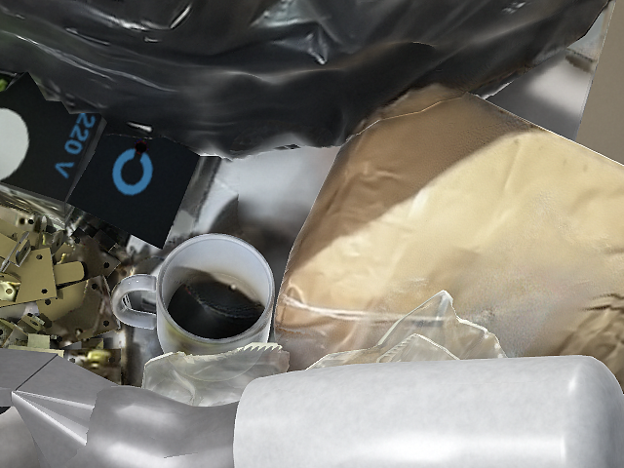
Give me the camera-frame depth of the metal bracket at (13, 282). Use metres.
1.67 meters.

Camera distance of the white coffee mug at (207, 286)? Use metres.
1.69 meters.

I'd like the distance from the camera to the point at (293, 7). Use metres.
1.56 meters.

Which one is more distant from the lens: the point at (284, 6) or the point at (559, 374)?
The point at (284, 6).

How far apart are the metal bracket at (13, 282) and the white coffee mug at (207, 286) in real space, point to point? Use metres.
0.14 meters.

